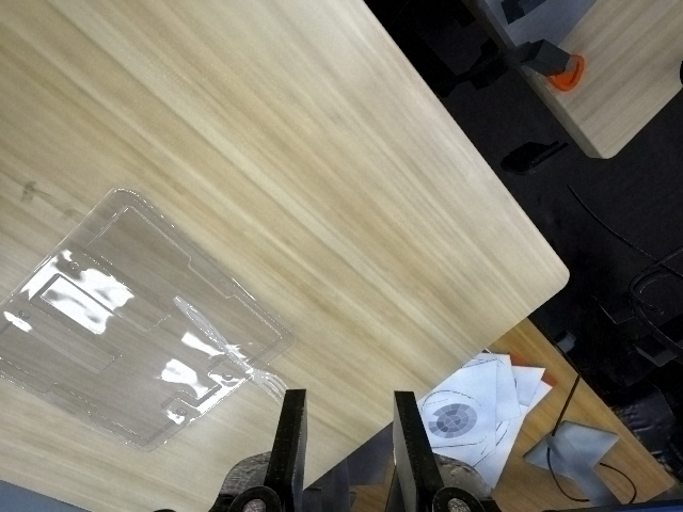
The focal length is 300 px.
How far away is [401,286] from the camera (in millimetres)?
333

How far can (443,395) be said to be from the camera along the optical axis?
2.068 ft

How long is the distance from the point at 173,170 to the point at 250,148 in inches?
2.78

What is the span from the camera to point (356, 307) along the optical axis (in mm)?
338

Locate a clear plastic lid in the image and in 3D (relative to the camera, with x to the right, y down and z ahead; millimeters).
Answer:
(121, 288), at (-214, 32, 292)

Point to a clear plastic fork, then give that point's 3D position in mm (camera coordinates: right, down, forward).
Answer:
(208, 331), at (-142, 80, 321)

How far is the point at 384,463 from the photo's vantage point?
0.69 m

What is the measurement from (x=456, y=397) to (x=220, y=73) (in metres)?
0.69

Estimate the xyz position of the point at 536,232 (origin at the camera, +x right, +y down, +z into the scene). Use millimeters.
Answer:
(210, -26, 323)

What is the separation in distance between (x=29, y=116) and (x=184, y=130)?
11.7cm

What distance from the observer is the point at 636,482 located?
0.84 m

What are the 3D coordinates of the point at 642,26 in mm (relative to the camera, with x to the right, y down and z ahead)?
(341, -260, 339)

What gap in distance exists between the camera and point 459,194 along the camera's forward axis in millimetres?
299

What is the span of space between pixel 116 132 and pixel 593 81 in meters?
0.51

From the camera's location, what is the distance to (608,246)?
1.40 meters

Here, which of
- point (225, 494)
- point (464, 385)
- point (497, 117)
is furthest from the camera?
point (497, 117)

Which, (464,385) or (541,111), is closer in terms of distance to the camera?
(464,385)

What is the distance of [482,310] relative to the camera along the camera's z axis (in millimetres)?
356

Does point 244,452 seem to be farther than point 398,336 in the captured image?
Yes
